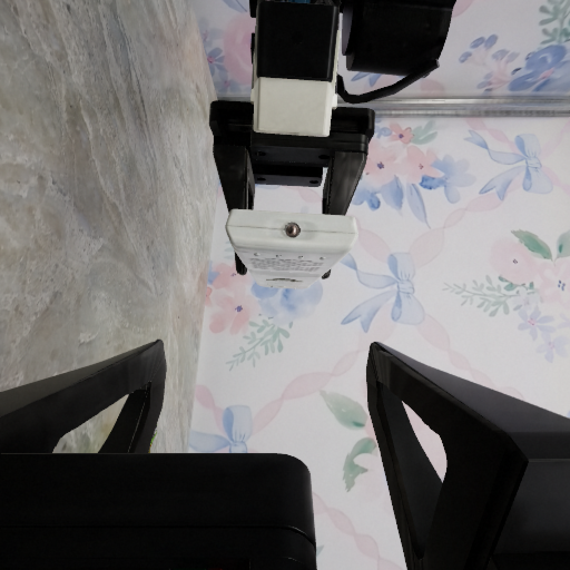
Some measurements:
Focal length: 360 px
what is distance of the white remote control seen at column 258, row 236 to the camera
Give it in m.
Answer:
about 0.128 meters
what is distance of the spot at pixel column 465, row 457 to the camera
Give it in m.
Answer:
about 0.064 meters
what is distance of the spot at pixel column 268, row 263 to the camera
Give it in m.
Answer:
about 0.160 meters
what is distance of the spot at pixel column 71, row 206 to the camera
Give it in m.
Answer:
about 0.261 meters
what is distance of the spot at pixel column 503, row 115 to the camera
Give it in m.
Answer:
about 0.764 meters
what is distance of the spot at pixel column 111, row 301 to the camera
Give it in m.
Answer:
about 0.319 meters
